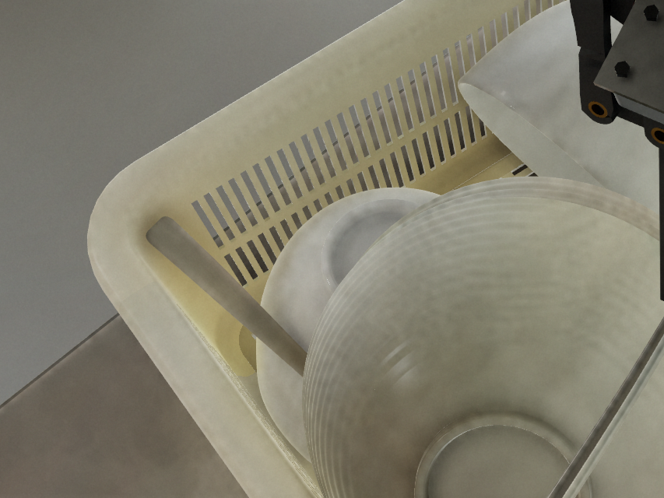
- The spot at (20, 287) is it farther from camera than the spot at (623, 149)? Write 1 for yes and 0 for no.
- 1
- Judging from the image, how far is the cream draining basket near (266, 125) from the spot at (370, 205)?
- 55 mm
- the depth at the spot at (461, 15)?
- 948 mm
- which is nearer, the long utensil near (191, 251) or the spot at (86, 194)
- The long utensil near (191, 251)
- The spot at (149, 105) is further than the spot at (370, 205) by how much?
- 1076 mm
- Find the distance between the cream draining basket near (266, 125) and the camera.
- 924 mm
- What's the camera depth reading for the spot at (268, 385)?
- 943 mm
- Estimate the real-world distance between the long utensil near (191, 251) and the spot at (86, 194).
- 1050 mm
